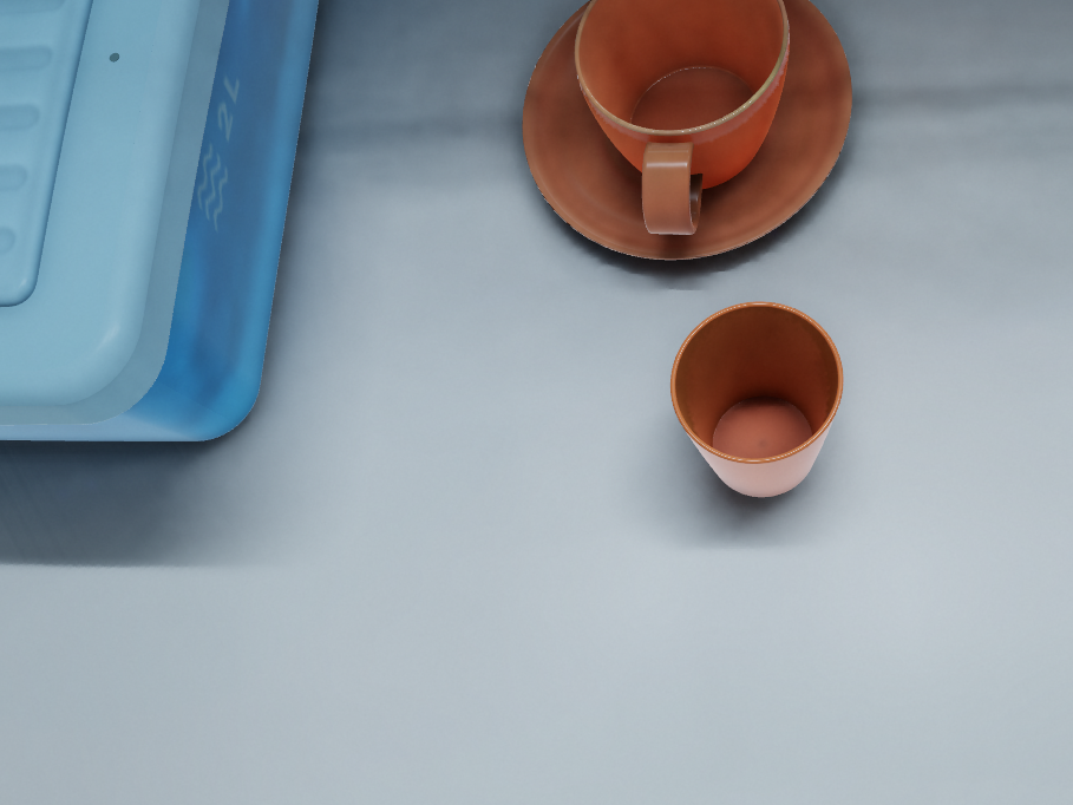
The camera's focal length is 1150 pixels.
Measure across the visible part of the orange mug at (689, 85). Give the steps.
Actual size ≈ 5.4 cm
Edges: (601, 127), (789, 38)
Apparent size = √((789 − 601)² + (127 − 38)²) = 208 px
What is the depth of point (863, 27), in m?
0.352
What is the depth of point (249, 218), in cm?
34.2
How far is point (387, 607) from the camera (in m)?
0.339
